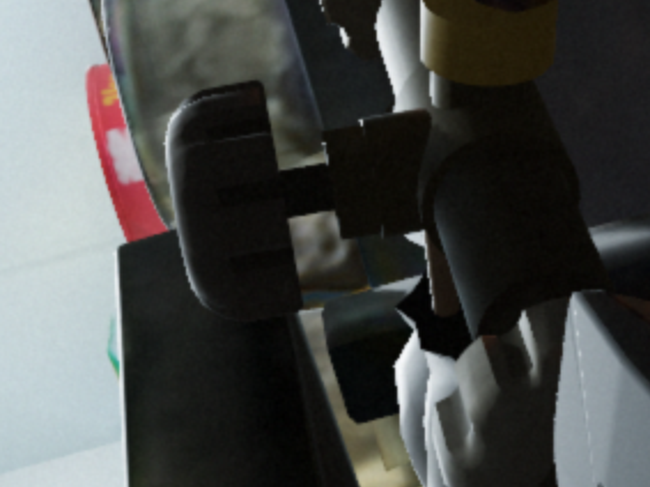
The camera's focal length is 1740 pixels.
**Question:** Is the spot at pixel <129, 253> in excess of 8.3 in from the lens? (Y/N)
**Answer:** Y

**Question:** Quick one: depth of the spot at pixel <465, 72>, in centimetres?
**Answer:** around 20.2 cm

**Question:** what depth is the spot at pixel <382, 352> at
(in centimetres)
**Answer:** around 47.9 cm

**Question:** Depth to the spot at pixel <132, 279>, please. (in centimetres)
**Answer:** around 48.3 cm

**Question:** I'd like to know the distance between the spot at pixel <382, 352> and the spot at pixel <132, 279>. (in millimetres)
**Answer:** around 72 mm

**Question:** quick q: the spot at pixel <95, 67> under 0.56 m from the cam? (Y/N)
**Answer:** N

